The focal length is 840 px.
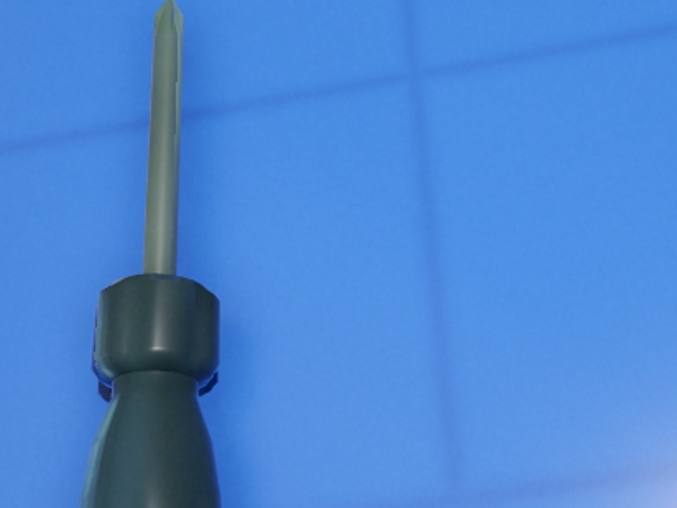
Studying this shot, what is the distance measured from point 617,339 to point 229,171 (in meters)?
0.09

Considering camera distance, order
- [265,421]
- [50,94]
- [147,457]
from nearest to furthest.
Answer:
1. [147,457]
2. [265,421]
3. [50,94]

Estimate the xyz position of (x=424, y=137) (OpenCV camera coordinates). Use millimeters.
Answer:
(18, -24, 173)

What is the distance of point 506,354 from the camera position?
0.493ft

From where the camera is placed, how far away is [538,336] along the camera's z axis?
0.15 meters

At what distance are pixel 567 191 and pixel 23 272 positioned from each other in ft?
0.36

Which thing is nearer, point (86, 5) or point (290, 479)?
point (290, 479)

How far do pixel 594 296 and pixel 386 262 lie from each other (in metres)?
0.04

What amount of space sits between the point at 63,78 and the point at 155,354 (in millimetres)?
86

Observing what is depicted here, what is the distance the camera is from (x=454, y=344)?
15.3 centimetres

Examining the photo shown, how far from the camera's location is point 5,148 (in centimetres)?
19.1

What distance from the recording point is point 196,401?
0.474ft

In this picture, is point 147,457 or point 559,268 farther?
point 559,268

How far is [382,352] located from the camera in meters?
0.15

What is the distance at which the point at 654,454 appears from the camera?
138mm

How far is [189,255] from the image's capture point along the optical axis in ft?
0.56

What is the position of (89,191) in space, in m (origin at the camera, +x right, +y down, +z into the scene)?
(-0.052, -0.013, 0.182)
